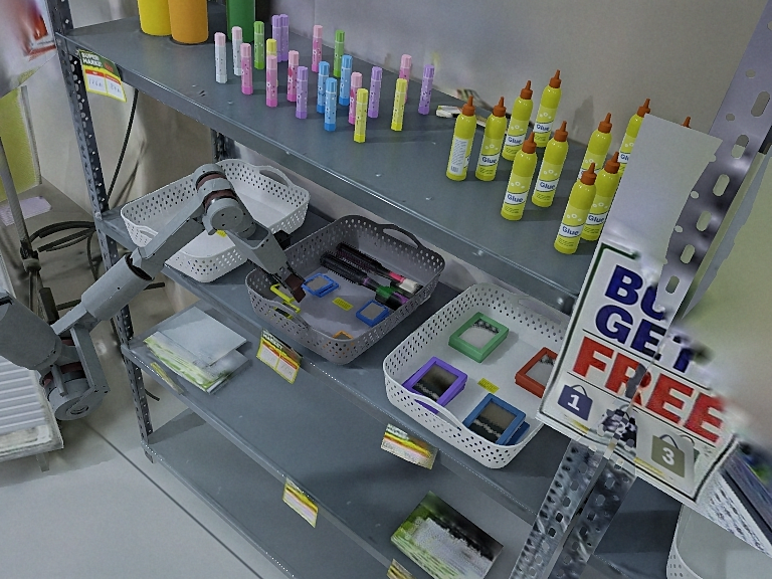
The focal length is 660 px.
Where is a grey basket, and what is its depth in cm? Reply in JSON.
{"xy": [314, 331], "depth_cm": 110.4}
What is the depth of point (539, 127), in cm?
100.6
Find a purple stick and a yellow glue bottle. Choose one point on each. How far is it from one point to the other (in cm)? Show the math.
Purple stick: at (301, 81), depth ≈ 97.8 cm
Yellow glue bottle: at (525, 110), depth ≈ 92.8 cm
Difference across the image ≈ 32.7 cm
Depth difference = 97.8 − 92.8 = 5.0 cm
Straight-line distance = √(difference across the image² + depth difference²) = √(32.7² + 5.0²) = 33.1 cm
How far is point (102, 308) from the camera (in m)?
0.950
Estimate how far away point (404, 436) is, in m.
1.066
